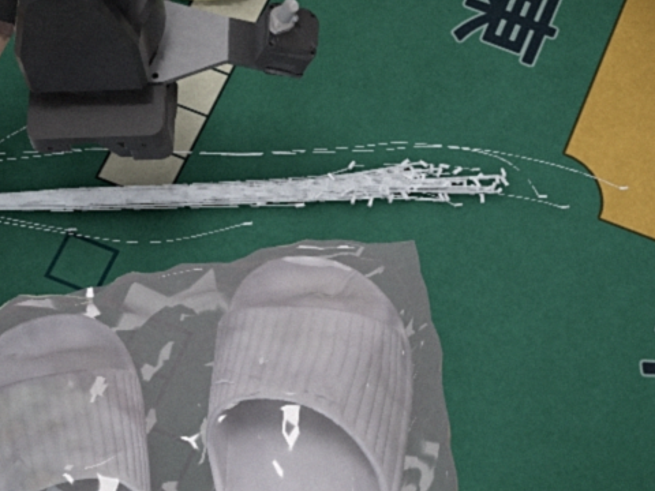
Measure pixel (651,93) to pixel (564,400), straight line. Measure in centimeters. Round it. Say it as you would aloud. Twenty-one centimetres
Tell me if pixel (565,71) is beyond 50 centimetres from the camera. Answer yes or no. Yes
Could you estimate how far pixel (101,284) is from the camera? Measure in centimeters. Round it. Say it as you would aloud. One hundred two centimetres
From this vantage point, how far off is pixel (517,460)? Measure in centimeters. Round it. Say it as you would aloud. Ninety-nine centimetres
